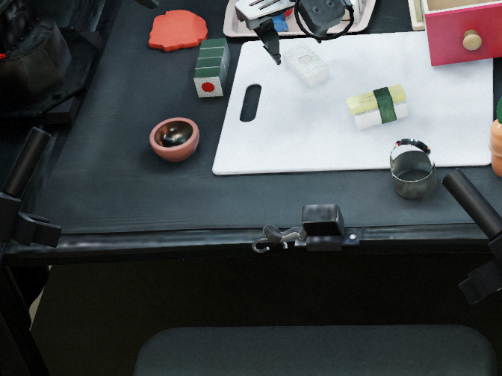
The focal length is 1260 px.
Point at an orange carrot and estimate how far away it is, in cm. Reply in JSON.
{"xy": [499, 146], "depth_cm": 152.1}
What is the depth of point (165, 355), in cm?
167.2
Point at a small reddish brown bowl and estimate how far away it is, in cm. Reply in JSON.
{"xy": [171, 145], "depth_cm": 170.9}
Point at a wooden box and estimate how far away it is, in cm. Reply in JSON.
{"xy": [457, 25], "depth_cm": 168.4}
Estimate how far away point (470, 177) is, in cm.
157.1
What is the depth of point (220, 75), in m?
1.780
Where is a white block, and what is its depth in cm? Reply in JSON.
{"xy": [296, 58], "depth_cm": 177.7}
